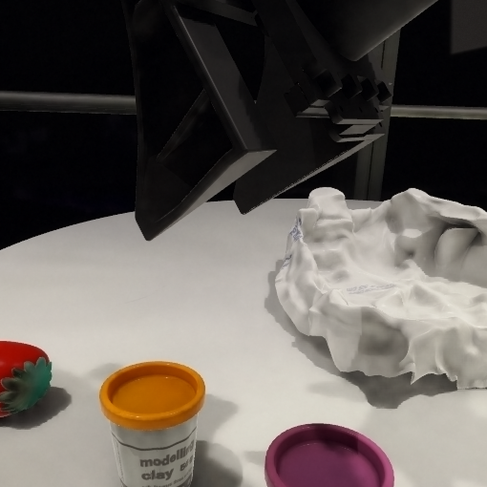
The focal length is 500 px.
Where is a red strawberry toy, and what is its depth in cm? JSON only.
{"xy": [8, 386], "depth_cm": 28.5}
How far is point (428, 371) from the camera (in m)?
0.337
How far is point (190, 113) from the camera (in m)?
0.168
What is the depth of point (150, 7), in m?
0.166
